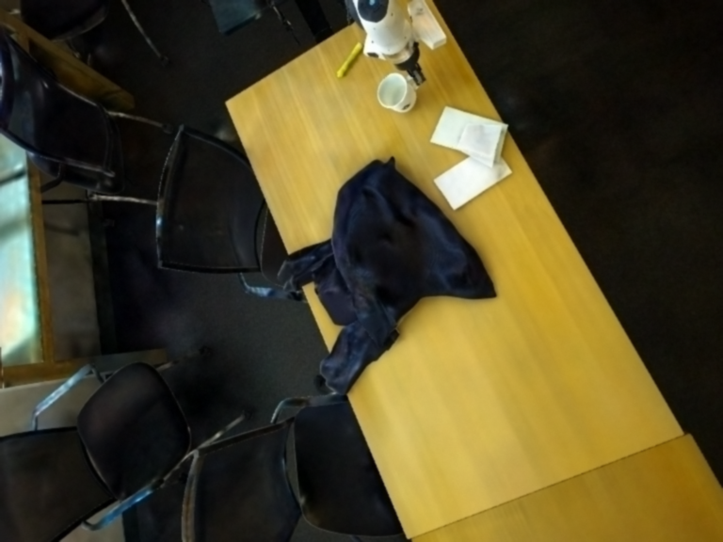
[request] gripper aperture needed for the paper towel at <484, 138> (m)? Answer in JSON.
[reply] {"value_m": 0.11}
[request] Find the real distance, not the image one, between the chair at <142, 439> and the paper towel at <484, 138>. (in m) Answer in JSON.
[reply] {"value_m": 1.71}
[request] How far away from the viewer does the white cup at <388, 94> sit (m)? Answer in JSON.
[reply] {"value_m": 1.20}
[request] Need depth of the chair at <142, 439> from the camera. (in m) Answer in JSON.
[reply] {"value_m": 1.62}
